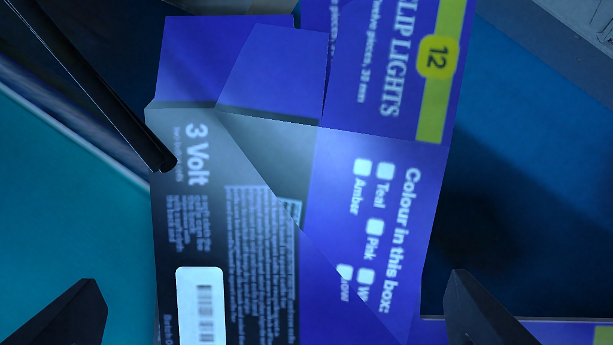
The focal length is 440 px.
the flat purple box seen at (x=378, y=95) depth ... 0.12 meters.
depth offset the spot at (x=10, y=64) relative to the spot at (x=340, y=14) ... 0.03 meters.
range to the spot at (x=582, y=165) ... 0.86 meters.
the spot at (x=445, y=130) ↔ the flat purple box seen at (x=378, y=95) distance ... 0.02 meters.
the spot at (x=290, y=163) compared to the spot at (x=579, y=46), nearer ... The spot at (x=290, y=163).
depth of the spot at (x=445, y=130) ... 0.11 meters.
the spot at (x=582, y=165) → the spot at (x=290, y=163) length ... 0.91 meters.
